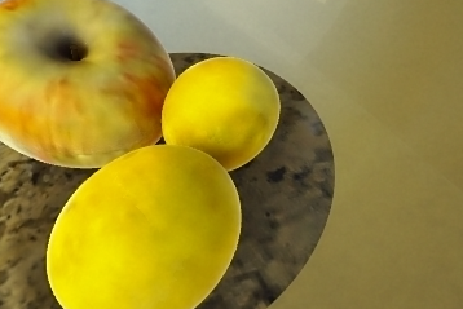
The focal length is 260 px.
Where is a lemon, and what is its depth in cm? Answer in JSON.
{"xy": [104, 260], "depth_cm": 6.2}
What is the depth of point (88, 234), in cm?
6.4
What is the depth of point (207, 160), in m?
0.09
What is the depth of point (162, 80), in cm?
12.2
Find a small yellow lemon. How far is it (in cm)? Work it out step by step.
Position in the image: (239, 119)
Endpoints: (172, 86), (274, 133)
Span in pixels = sqrt((274 - 172)^2 + (133 - 86)^2) = 112 px
True span ≈ 5.0 cm
Distance from the camera = focal length * true span / span in pixels = 260 * 5.0 / 112 = 11.6 cm
